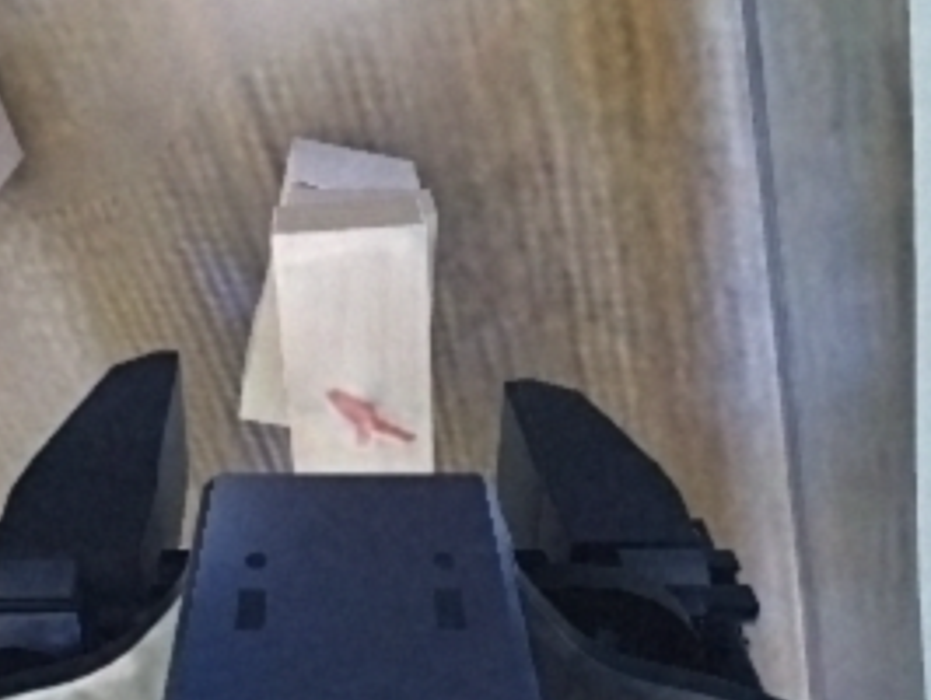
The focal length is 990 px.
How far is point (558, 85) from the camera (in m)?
0.232
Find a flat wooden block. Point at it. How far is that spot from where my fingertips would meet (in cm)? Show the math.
Where the fingertips would meet: pixel (343, 413), depth ≈ 16.6 cm
Flat wooden block: pixel (341, 253), depth ≈ 18.3 cm
Forward = object depth - fingertip depth = 18.3 - 16.6 = 1.7 cm
Right of the fingertips ≈ 0.0 cm
Down from the fingertips ≈ -2.6 cm
Total distance = √(forward² + right² + down²) = √(1.7² + 0.0² + (-2.6)²) = 3.1 cm
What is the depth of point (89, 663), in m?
0.102
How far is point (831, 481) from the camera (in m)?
0.272
